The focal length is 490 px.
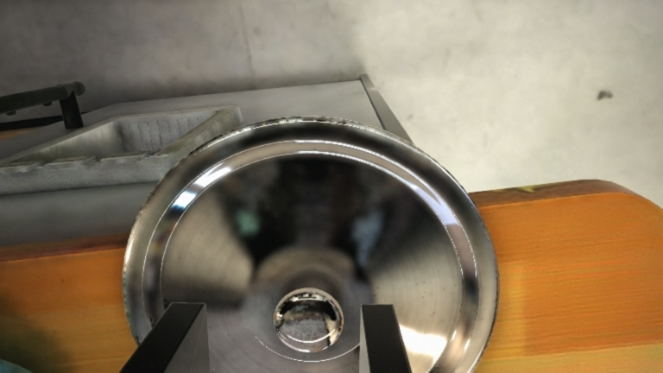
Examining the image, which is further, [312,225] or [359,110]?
[359,110]

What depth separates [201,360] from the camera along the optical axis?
99mm

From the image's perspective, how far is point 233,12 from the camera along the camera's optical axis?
65.1cm

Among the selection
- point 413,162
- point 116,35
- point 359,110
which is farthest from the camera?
point 116,35

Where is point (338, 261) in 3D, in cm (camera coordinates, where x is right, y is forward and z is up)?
(0.2, 12.4, -1.9)

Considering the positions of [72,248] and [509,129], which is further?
[509,129]

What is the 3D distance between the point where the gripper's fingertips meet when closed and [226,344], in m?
0.04

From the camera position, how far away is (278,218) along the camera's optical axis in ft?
0.40

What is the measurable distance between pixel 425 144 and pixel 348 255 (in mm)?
600

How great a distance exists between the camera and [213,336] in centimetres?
13.4

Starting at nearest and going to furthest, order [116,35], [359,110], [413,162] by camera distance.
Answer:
[413,162], [359,110], [116,35]

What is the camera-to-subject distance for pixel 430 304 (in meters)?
0.13

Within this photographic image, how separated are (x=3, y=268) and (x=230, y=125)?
0.23 m

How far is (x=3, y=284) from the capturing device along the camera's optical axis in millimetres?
132

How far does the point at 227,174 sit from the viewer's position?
0.397 ft

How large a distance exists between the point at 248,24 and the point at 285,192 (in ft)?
1.92

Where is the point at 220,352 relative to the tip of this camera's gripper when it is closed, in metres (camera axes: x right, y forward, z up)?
(-0.021, 0.030, -0.013)

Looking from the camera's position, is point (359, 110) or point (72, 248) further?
point (359, 110)

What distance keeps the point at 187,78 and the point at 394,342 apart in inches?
25.67

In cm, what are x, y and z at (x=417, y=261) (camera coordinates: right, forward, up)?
(2.2, 12.6, -1.9)

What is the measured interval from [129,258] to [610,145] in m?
0.74

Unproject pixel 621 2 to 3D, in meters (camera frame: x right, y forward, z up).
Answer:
(0.383, 0.643, 0.243)

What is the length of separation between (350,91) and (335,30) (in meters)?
0.17

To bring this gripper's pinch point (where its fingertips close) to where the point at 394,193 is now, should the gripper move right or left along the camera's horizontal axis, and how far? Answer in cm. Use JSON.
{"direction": "right", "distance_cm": 2.6}

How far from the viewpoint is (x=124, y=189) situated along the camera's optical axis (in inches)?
9.07

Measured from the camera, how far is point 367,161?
0.390 ft
